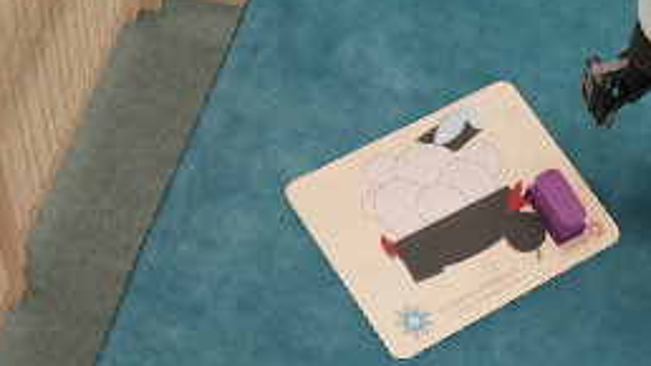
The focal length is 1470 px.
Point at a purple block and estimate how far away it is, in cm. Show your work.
Position in the image: (558, 195)
Edges: (537, 176), (577, 236)
Apparent size = √((577 - 537)² + (236 - 176)²) = 72 px
Real size ≈ 6.8 cm
Distance from the camera = focal length · real size / apparent size = 1470 · 6.8 / 72 = 138.8 cm
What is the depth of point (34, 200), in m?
2.03
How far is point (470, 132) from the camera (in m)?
1.44
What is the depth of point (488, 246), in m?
1.39
